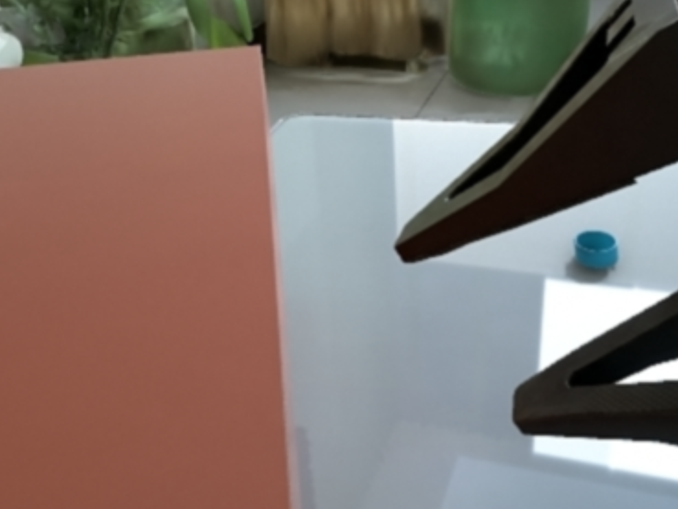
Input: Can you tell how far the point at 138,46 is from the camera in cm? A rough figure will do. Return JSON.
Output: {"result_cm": 161}
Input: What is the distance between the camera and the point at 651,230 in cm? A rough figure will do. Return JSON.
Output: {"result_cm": 41}
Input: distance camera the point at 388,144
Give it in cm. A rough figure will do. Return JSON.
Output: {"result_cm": 53}
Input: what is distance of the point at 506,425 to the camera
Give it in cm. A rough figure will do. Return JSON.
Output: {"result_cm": 29}
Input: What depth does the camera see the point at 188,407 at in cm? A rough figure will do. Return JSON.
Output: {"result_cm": 13}
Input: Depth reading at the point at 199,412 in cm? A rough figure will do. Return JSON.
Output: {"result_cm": 13}
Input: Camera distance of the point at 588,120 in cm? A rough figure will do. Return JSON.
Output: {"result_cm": 13}
